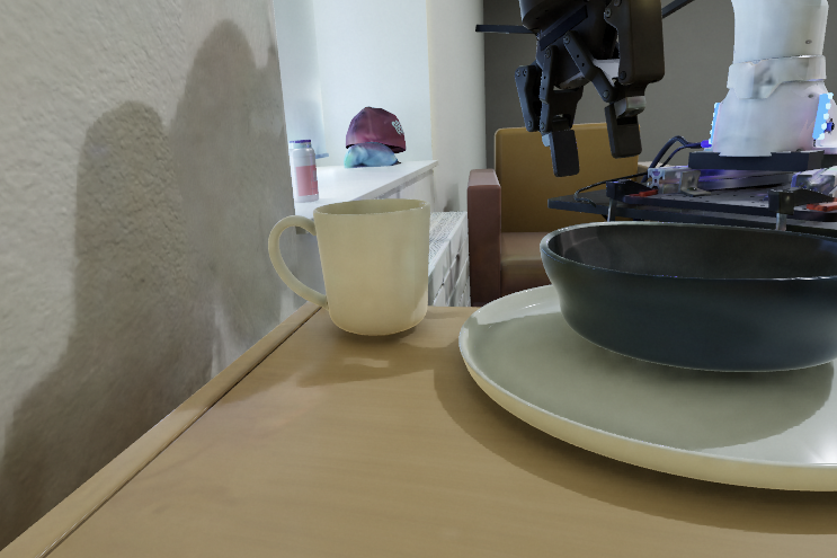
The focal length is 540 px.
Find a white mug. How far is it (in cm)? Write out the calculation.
Pixel: (361, 276)
Edges: (273, 267), (428, 267)
Span in the image = 428 - 273 = 155 px
Physical span ≈ 12.3 cm
Distance from the camera = focal length × physical span / span in the image = 540 × 12.3 / 155 = 42.9 cm
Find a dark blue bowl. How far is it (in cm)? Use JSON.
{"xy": [775, 322], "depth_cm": 25.5}
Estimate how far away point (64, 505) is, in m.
0.238
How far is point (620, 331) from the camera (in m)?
0.297
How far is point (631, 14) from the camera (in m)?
0.347
